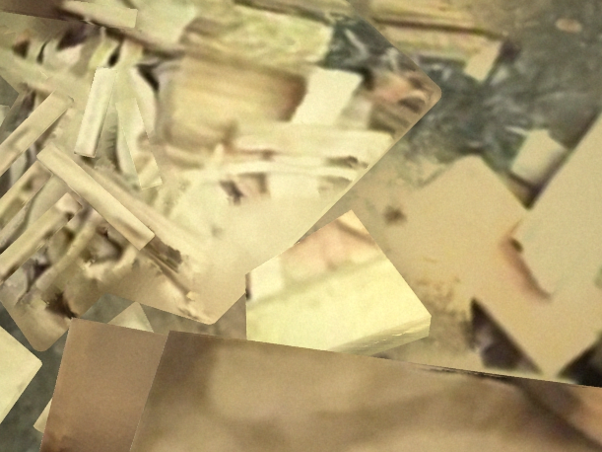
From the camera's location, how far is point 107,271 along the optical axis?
0.650 m

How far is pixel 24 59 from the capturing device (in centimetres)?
67.4

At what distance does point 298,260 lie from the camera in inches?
25.20

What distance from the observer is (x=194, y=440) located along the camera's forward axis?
22.73 inches

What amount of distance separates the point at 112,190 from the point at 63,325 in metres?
0.041

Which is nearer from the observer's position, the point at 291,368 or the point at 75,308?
the point at 291,368

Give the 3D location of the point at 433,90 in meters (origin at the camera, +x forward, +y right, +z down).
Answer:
(0.676, 0.039, -0.041)

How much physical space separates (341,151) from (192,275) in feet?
0.188

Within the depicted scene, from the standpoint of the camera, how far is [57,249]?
653 mm

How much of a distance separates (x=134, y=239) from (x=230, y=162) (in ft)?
0.125

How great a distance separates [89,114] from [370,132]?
83mm

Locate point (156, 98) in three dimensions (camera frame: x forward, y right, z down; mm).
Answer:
(654, -42, -37)

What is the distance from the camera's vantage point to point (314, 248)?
641 mm

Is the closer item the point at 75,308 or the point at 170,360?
the point at 170,360

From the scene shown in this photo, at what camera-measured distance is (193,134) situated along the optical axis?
65.2cm

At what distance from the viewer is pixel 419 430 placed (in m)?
0.579

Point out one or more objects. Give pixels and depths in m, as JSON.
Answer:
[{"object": "offcut", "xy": [314, 303], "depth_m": 0.636}]

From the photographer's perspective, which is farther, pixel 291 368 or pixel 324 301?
pixel 324 301
